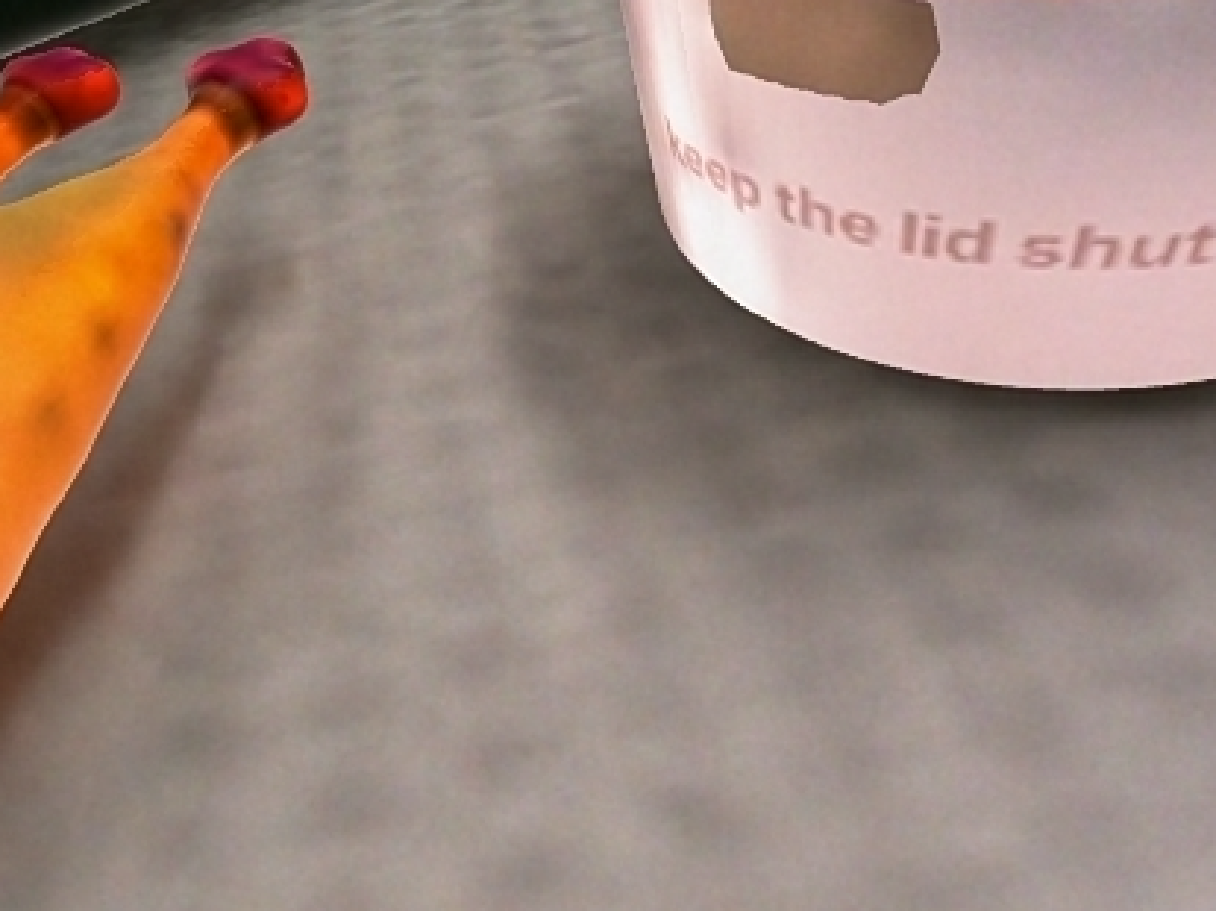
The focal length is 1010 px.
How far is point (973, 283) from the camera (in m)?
0.074
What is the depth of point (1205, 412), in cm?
8.0
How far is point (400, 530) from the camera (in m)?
0.087
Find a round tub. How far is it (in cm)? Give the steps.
Location: (779, 48)
Edges: (711, 22), (936, 58)
Apparent size = √((936 - 711)² + (58 - 22)²) = 228 px
Real size ≈ 1.6 cm
Distance = focal length × real size / apparent size = 1010 × 1.6 / 228 = 7.1 cm
